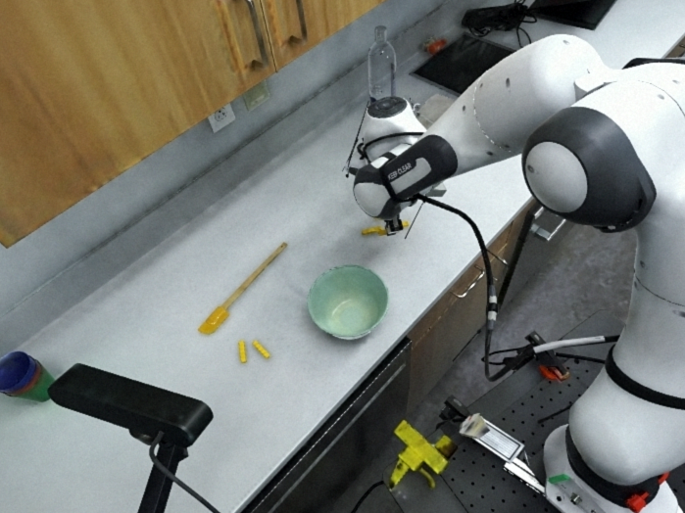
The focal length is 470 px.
Has the green bowl located at (341, 291) got more than 30 inches of space between it and the camera? True or false? Answer: true
Report the depth value at the blue cup located at (9, 367). In inches, please. Answer: about 37.2 inches
What is the depth value of the black power brick located at (506, 20), in inches? Answer: about 62.2 inches
How far into the scene is the spatula located at (218, 317), counting from the camera, in inches? Answer: about 41.6 inches
The spot at pixel (108, 34) — depth, in inches? Answer: about 20.8 inches
What's the camera depth reading for the spot at pixel (260, 247), in inches? Answer: about 46.0 inches
Depth estimate for the spot at pixel (633, 96), please. In inches, please. Answer: about 16.1 inches
What's the spatial distance between the spot at pixel (265, 92) and the spatula located at (218, 317), in inches? Answer: about 22.7 inches
